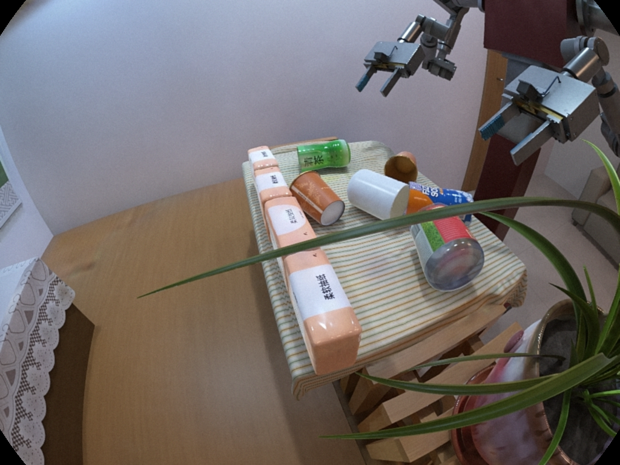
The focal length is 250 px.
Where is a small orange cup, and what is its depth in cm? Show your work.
Position in the image: (332, 207)
Opposite edges: (297, 176), (336, 221)
Apparent size = sqrt((336 - 297)**2 + (221 - 176)**2) = 60 px
Physical size ~ 10.6 cm
Distance = focal length * physical size / apparent size = 250 * 10.6 / 60 = 44.2 cm
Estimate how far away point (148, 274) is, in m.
0.77
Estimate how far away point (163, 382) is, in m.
0.49
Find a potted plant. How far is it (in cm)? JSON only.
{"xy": [557, 378], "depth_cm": 4.3}
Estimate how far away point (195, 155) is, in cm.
110.8
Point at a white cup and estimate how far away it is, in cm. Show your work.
Position in the image: (370, 184)
Opposite edges: (370, 214), (385, 175)
Apparent size = sqrt((385 - 370)**2 + (214 - 175)**2) = 42 px
Physical size ~ 7.3 cm
Distance = focal length * physical size / apparent size = 250 * 7.3 / 42 = 43.5 cm
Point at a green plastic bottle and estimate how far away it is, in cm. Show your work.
Position in the image: (319, 154)
Opposite edges: (322, 143), (325, 167)
Apparent size = sqrt((325 - 322)**2 + (167 - 143)**2) = 24 px
Physical size ~ 5.9 cm
Distance = focal length * physical size / apparent size = 250 * 5.9 / 24 = 61.5 cm
